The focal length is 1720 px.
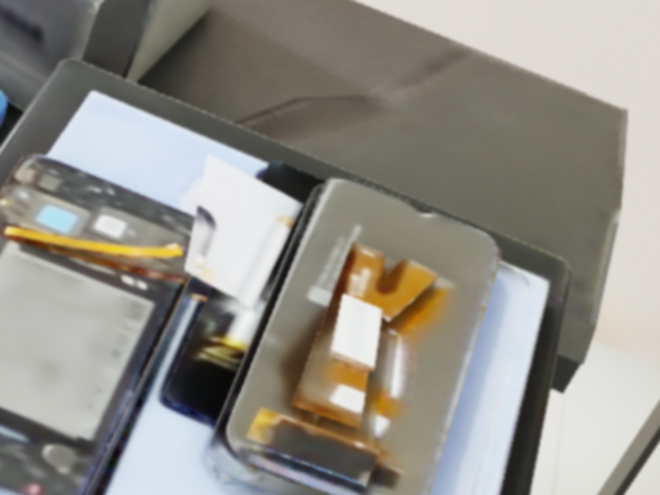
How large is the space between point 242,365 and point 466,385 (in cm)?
9.6

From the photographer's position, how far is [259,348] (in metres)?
0.59

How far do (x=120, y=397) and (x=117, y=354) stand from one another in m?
0.02

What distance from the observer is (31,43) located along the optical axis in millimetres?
748

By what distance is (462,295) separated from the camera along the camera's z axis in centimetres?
65.4

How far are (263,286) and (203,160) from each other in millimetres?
78

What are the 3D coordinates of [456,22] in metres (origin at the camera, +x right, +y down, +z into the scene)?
(0.135, -0.241, 1.855)

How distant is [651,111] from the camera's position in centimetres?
186.9

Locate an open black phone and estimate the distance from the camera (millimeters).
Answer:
(48, 371), 561 millimeters

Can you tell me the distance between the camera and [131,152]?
679 millimetres

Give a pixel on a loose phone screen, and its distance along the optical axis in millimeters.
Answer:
[322, 425], 571 millimeters

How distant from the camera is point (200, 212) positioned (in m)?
0.65

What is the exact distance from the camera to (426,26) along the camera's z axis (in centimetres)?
186.4

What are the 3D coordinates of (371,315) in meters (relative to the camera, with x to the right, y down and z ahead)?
(0.015, 0.024, 0.609)

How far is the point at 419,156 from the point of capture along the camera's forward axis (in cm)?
85.5

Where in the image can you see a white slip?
(250,206)
